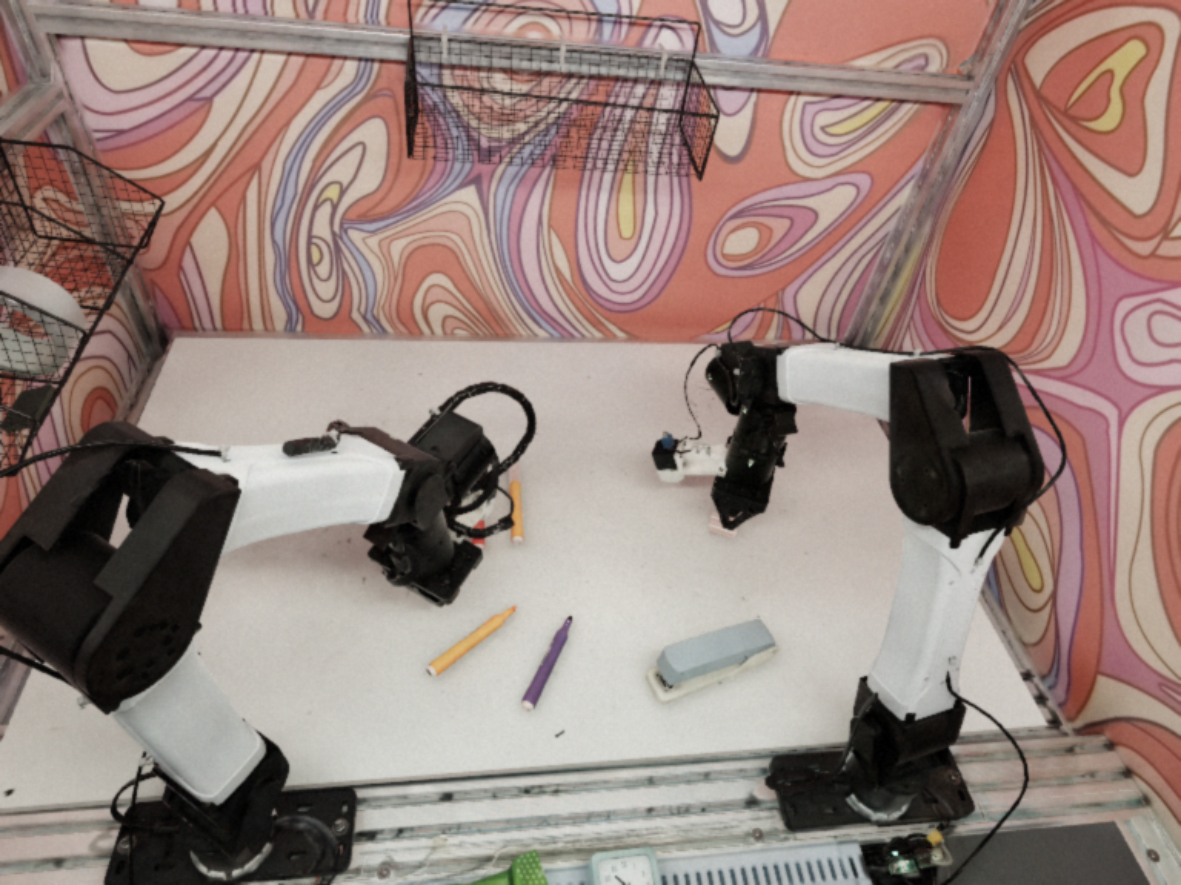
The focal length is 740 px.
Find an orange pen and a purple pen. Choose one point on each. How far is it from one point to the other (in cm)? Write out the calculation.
Orange pen: at (452, 652), depth: about 80.8 cm
Purple pen: at (534, 696), depth: about 78.3 cm
Offset across the image: about 10.0 cm
Depth offset = 80.8 - 78.3 = 2.5 cm
Total distance = sqrt(offset across the image^2 + depth offset^2) = sqrt(10.0^2 + 2.5^2) = 10.3 cm
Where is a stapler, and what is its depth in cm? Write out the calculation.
Location: (709, 669)
Opposite edges: (647, 682), (770, 632)
Apparent size = sqrt((770 - 647)^2 + (682 - 632)^2) = 133 px
Real size: about 14.9 cm
Distance = focal length * real size / apparent size = 740 * 14.9 / 133 = 82.9 cm
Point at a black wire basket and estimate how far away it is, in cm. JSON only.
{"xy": [65, 377], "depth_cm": 62.9}
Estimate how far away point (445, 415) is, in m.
0.69
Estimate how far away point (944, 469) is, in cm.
52.8
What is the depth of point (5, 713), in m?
0.75
